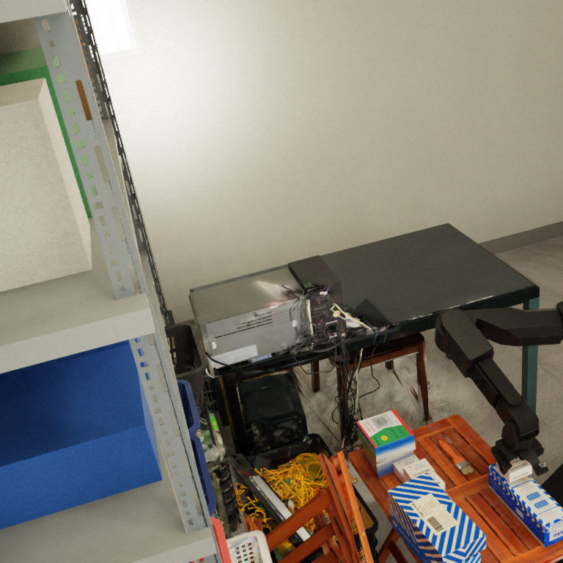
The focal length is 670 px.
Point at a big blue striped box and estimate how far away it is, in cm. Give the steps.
Pixel: (426, 506)
Endpoints: (406, 481), (468, 557)
Size in pixels = sqrt((468 - 406)^2 + (557 - 481)^2) = 98 px
Physical size: about 25.2 cm
Distance = focal length * physical size / size in pixels = 670 * 25.2 / 98 = 172.3 cm
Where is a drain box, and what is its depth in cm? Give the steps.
Pixel: (385, 443)
Endpoints: (362, 443), (409, 428)
Size in pixels = sqrt((409 - 362)^2 + (443 - 428)^2) = 49 px
Physical size: about 15.1 cm
Distance = focal length * physical size / size in pixels = 670 * 15.1 / 49 = 206.5 cm
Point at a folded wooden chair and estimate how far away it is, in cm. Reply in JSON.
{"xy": [339, 484], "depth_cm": 176.2}
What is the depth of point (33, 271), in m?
0.936
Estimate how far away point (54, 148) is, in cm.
88.2
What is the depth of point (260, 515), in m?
2.078
